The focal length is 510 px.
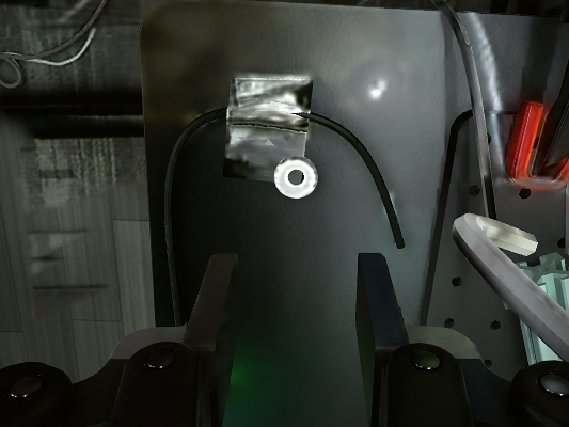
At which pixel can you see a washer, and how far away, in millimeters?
(303, 187), 262 millimeters

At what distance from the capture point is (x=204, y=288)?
107 mm

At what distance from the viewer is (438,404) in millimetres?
72

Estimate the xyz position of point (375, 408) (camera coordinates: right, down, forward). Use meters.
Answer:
(0.017, 0.036, 0.094)

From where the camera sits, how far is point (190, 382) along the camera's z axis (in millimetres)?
77

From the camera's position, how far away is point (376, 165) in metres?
0.26

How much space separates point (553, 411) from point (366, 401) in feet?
0.13

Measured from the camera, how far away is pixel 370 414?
9.6 cm

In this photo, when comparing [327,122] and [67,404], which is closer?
[67,404]

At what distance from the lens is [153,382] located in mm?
77

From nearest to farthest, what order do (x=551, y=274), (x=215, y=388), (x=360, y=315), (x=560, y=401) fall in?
(x=560, y=401)
(x=215, y=388)
(x=360, y=315)
(x=551, y=274)

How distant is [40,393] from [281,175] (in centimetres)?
19.4

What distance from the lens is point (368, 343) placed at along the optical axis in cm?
10.0

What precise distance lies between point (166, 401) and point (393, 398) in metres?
0.03

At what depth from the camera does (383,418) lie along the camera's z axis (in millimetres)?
88

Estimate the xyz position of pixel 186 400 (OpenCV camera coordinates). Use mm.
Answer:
(-14, 27, 74)

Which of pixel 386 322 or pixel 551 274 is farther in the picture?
pixel 551 274

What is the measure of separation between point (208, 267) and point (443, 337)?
53 millimetres
